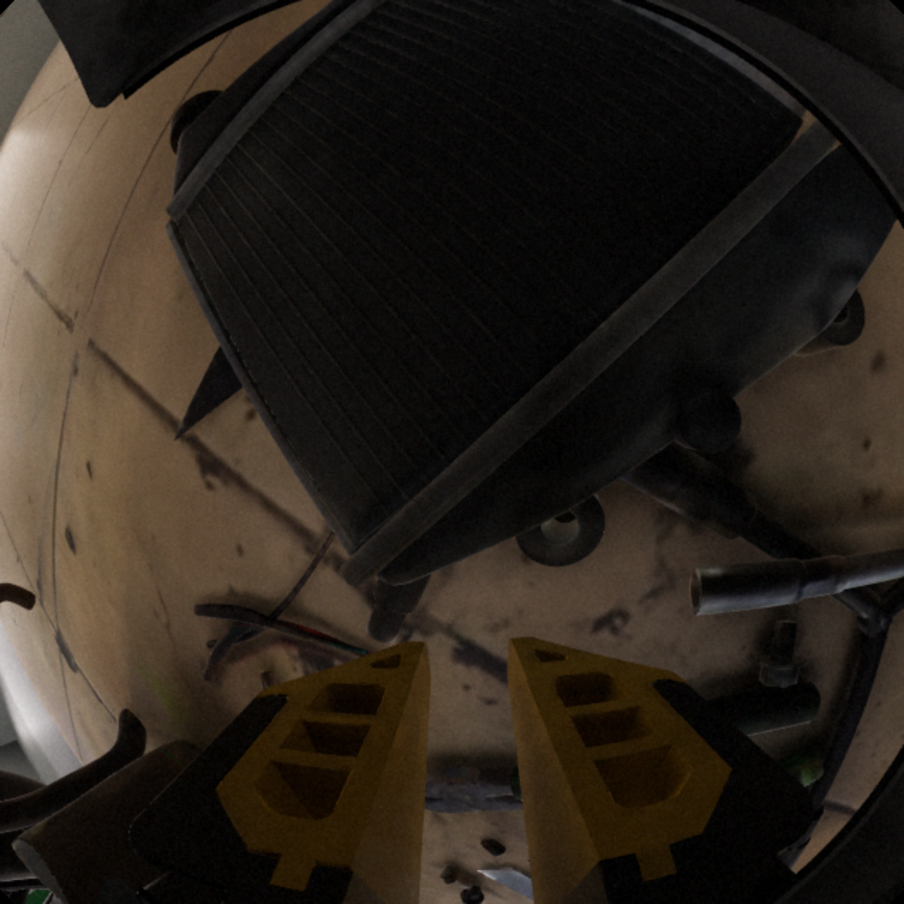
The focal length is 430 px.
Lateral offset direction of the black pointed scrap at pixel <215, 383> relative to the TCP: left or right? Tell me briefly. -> The black pointed scrap at pixel <215, 383>? left.
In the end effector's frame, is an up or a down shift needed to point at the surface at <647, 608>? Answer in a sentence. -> In the gripper frame, pointing straight at the surface at <647, 608> requires the gripper to move down.
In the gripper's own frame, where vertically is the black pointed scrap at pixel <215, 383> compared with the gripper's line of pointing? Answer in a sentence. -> It's 44 millimetres up.
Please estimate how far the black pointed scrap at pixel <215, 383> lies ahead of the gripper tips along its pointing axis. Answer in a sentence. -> I'd say 96 millimetres.
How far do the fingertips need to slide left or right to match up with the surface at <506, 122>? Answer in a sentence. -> It comes to 10 millimetres to the right.
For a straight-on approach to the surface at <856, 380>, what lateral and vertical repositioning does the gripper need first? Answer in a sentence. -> Move 121 millimetres to the right and 63 millimetres up.
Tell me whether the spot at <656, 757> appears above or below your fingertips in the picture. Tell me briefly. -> In the picture, the spot at <656, 757> is below the fingertips.
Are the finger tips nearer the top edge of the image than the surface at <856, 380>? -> No.
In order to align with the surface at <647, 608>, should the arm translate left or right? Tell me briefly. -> Right, judging by the image.
